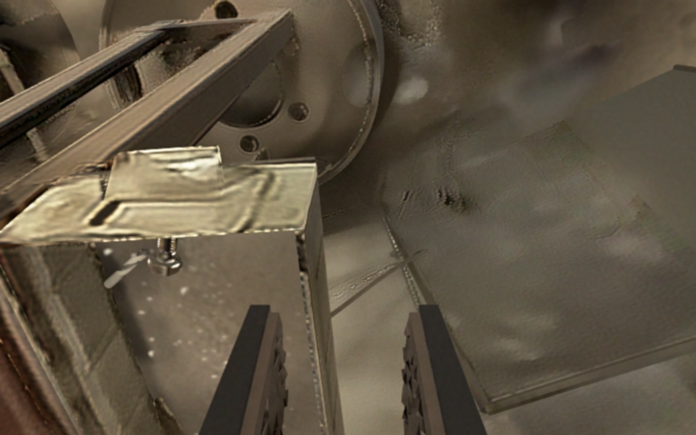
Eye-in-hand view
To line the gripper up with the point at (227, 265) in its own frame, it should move 7cm left and 8cm down.
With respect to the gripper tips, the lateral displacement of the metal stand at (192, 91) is 14cm left.
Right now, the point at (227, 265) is 19cm from the gripper tips.
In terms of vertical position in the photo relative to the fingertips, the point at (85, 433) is further down.
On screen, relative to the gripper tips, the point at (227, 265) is higher.
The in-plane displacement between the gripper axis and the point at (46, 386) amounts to 15cm left and 11cm down.
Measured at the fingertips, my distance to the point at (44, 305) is 19cm.
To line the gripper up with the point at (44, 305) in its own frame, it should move 14cm left and 7cm down.
